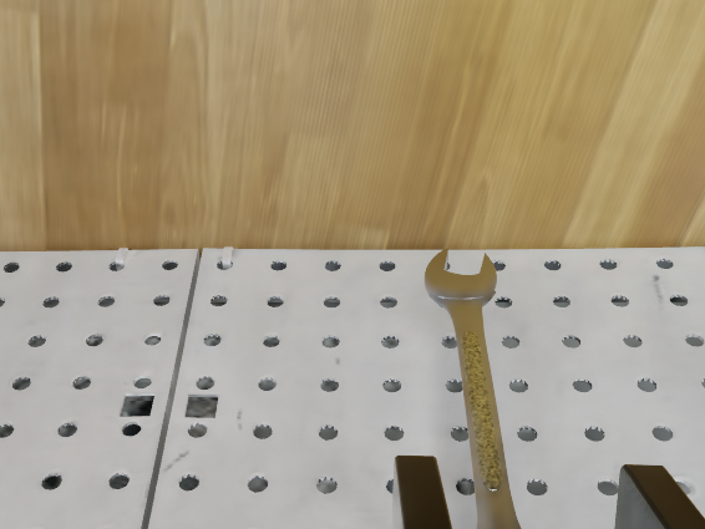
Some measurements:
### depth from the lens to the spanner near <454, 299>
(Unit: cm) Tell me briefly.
Roughly 37.0 centimeters.

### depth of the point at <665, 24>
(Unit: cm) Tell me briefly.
Roughly 38.9 centimeters.

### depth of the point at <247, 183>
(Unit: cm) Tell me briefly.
Roughly 43.3 centimeters.

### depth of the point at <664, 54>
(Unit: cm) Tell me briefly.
Roughly 39.6 centimeters.

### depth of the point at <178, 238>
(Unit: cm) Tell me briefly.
Roughly 45.2 centimeters.

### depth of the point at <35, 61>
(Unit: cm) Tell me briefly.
Roughly 39.6 centimeters.

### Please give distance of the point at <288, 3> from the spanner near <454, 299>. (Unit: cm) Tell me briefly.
Close to 13.5 centimeters.

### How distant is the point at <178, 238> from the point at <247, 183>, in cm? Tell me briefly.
Around 4.7 centimeters.

